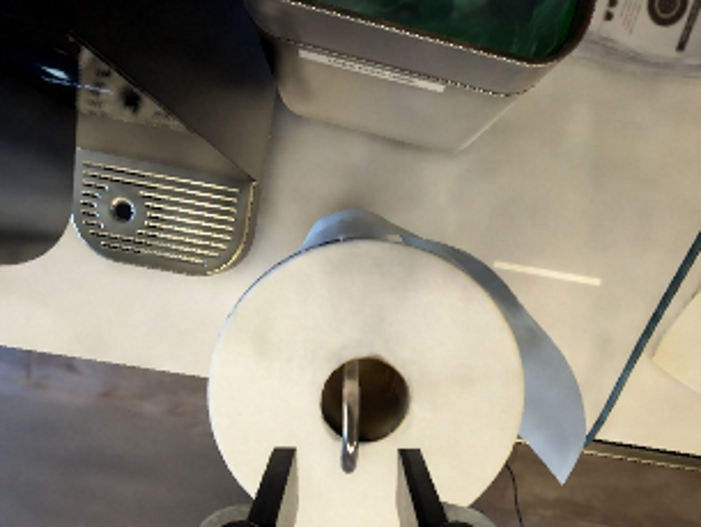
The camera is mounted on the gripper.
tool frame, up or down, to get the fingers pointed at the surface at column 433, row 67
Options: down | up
up

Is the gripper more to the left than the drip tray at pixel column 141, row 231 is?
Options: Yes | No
No

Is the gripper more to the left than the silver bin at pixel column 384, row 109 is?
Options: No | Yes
Yes

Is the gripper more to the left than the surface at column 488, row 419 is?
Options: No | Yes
Yes

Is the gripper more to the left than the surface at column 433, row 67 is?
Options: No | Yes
Yes

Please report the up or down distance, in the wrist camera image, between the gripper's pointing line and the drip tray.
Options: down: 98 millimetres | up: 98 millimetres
up: 98 millimetres

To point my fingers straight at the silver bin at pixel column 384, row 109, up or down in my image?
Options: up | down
up

